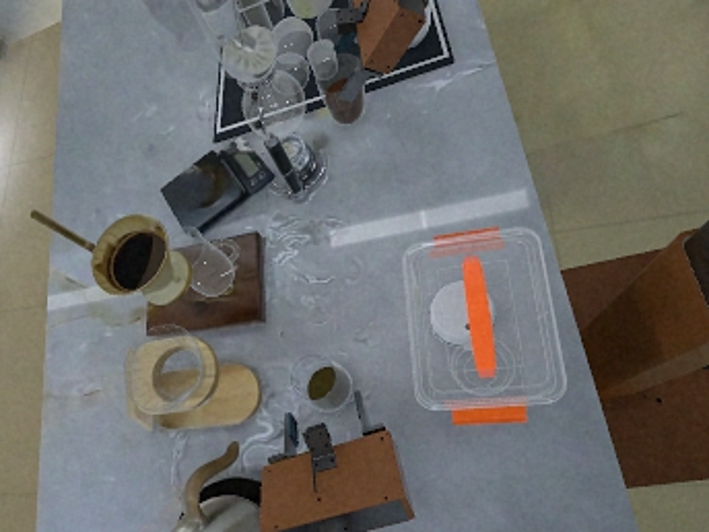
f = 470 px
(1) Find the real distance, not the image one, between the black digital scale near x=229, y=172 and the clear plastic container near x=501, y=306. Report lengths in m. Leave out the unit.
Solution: 0.555
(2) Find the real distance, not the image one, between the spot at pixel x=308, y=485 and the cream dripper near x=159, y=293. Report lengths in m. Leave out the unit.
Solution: 0.339
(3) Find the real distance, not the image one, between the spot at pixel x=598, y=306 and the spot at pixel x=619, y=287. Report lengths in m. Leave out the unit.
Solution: 0.070
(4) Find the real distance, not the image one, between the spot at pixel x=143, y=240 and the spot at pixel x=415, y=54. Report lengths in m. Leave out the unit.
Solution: 0.585
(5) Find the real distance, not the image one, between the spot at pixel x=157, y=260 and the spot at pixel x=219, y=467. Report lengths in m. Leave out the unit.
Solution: 0.284
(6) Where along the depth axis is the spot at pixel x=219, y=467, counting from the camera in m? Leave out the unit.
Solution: 0.549
